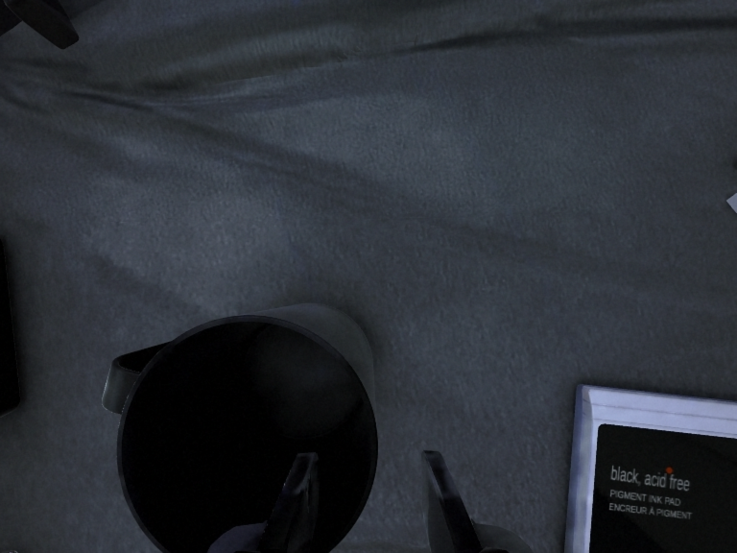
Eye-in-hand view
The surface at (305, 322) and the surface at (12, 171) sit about 0.264 m from each other.
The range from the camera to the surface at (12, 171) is 0.199 m.
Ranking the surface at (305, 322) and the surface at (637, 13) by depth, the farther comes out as the surface at (637, 13).
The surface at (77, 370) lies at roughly 0.194 m from the camera.
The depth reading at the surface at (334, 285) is 0.195 m.
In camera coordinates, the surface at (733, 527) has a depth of 0.169 m.
